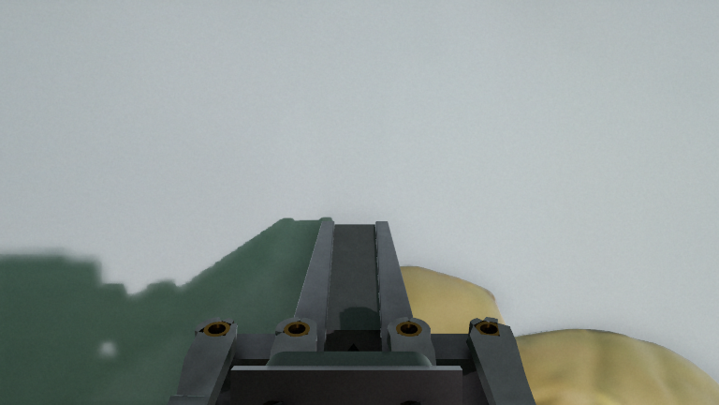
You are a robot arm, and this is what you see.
(1) Is the distance from the camera to point column 55, row 208 smaller than the distance from the camera to point column 242, row 384? Return a boolean.
Solution: false
(2) Is the distance from the camera to point column 18, row 404 smaller than the distance from the camera to point column 445, row 1? Return a boolean.
Solution: true
(3) Is the distance from the camera to point column 506, row 240 smaller than the distance from the camera to point column 499, row 381? Return a boolean.
Solution: false
(4) Checking: how far is point column 55, row 208 from point column 518, row 142?
Solution: ~7.3 inches
(5) Would you say point column 518, row 142 lies more than 4 inches from where the camera is? Return a boolean.
Solution: true
